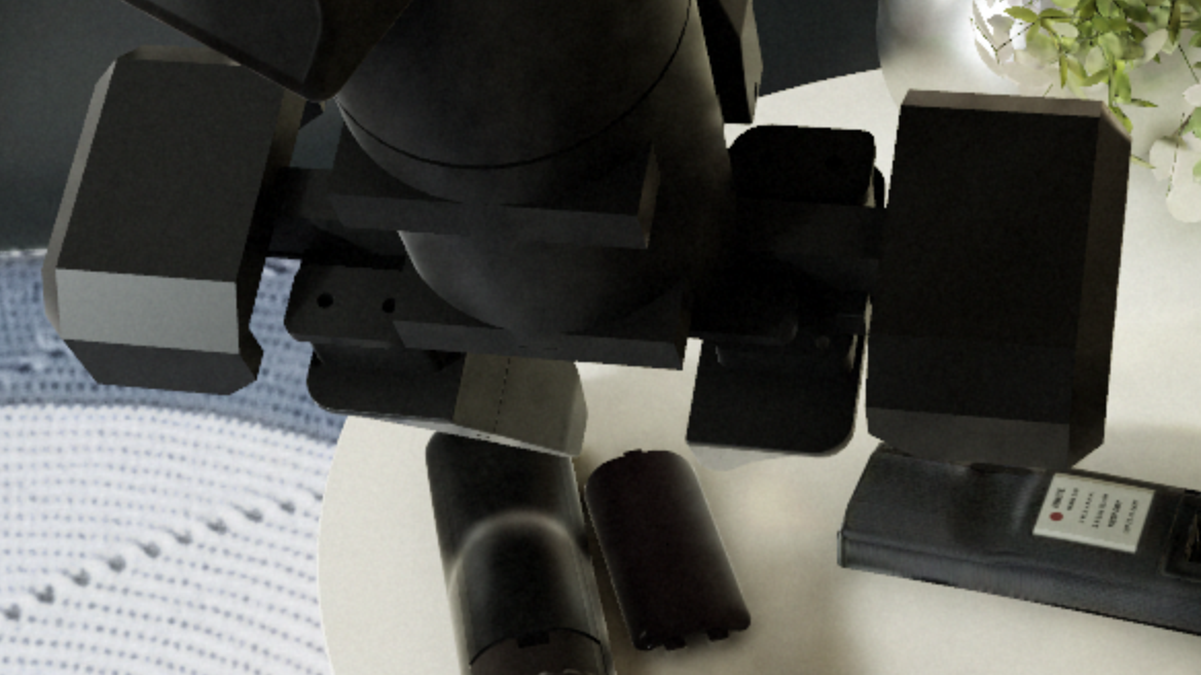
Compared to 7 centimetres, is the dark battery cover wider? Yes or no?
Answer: No
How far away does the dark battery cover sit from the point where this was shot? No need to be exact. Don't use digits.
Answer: Sixty-seven centimetres
